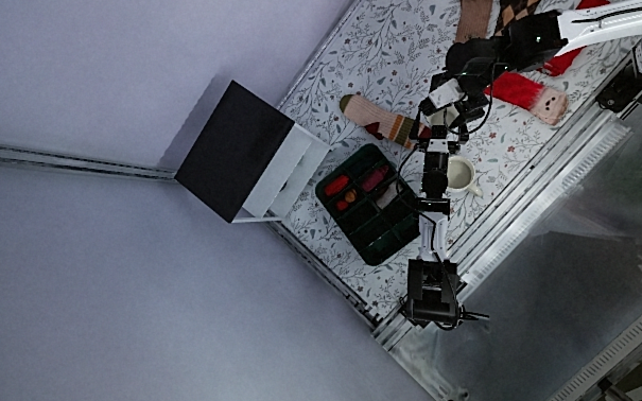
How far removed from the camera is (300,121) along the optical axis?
4.024ft

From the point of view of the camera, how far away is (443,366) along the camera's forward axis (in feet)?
3.531

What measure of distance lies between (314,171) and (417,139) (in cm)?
38.4

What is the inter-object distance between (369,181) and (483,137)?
35.3 cm

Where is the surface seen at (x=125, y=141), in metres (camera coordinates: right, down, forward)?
(-0.467, -0.141, 0.857)

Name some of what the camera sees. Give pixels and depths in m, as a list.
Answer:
- dark red rolled sock [366,181]: 1.095 m
- striped beige sock [386,124]: 1.130 m
- white shelf [246,145]: 0.866 m

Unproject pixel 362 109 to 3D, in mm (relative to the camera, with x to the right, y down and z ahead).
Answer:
(133, -291, 1159)

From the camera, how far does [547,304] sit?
1.002m

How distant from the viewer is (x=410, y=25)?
1128 millimetres

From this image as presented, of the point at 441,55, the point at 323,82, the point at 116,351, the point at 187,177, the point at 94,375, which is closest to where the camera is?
the point at 94,375

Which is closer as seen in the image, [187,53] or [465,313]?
[187,53]

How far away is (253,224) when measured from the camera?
124.3cm

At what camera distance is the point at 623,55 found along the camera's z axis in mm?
966

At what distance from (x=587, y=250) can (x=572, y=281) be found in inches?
3.58

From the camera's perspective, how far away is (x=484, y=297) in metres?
1.046

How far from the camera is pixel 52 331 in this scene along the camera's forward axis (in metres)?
0.464

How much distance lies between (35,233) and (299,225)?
754 mm

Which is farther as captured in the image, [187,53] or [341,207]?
[341,207]
